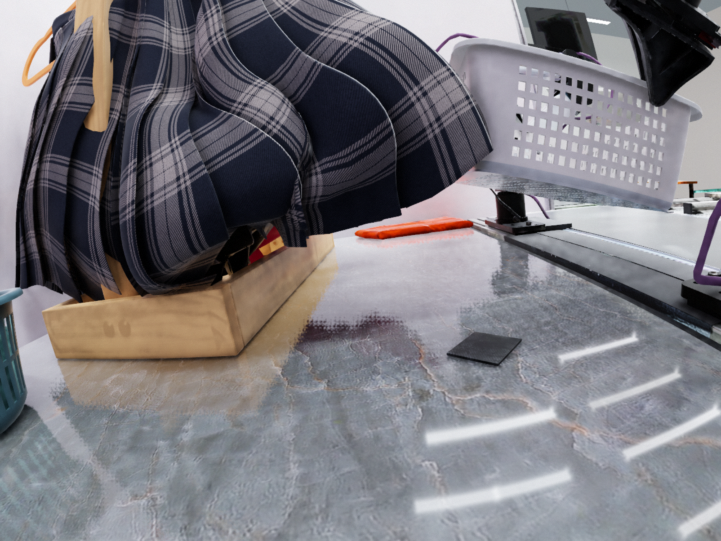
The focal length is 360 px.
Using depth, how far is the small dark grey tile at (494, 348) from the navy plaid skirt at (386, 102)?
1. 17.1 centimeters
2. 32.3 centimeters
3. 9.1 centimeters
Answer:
1
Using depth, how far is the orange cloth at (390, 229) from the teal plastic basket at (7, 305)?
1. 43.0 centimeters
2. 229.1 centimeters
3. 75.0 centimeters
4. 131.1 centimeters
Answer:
3
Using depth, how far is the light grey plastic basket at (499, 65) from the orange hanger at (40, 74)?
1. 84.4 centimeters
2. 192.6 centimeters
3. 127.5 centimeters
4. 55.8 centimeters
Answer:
4
